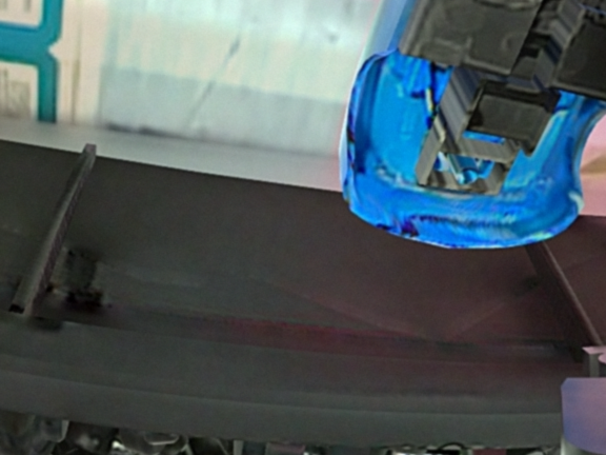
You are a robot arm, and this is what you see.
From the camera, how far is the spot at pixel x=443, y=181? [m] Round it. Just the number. 0.14
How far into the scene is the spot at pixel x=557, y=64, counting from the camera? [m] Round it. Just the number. 0.12
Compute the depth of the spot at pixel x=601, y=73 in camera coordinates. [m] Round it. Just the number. 0.12
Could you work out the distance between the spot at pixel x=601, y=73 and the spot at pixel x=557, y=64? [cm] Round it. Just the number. 1
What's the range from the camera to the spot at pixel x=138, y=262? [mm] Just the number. 165
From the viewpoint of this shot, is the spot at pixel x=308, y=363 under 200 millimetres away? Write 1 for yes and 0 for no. 1
